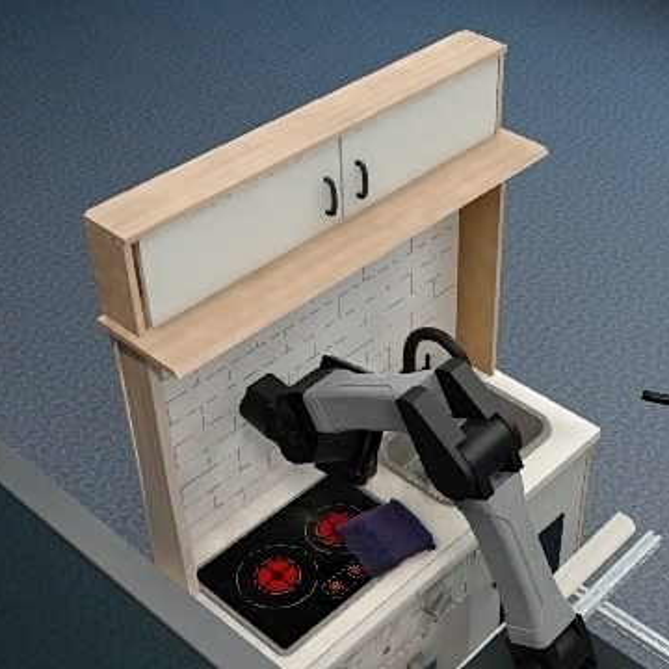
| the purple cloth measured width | 0.11 m |
